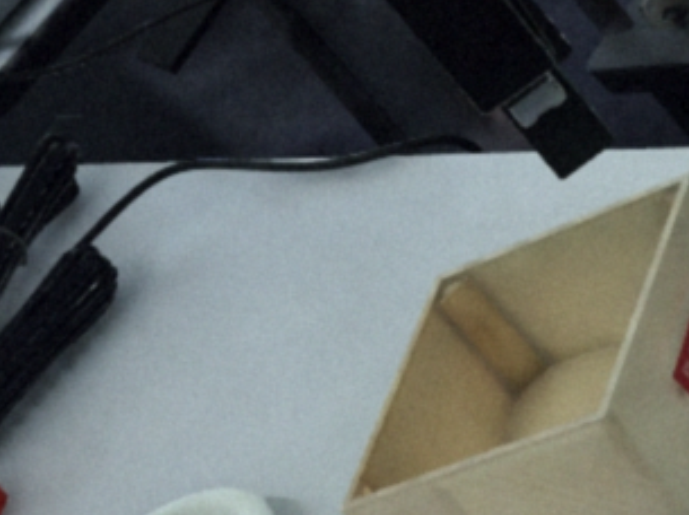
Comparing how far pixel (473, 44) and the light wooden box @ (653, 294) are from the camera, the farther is the light wooden box @ (653, 294).
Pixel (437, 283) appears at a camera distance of 1.4 meters.
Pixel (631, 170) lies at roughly 1.5 meters from the camera.
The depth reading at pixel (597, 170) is 1.5 meters.
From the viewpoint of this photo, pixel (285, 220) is 1.7 meters away.
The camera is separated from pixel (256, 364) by 1.6 meters.
